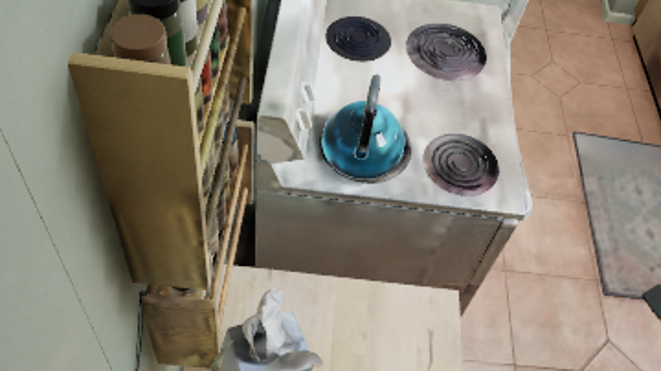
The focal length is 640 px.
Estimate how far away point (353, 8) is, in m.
1.89
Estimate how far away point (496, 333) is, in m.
2.30
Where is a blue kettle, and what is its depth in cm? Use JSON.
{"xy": [355, 146], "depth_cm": 144.3}
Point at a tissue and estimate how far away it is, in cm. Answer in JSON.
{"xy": [274, 342], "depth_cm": 106.5}
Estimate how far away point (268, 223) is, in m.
1.59
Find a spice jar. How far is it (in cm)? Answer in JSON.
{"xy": [149, 48], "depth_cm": 51.1}
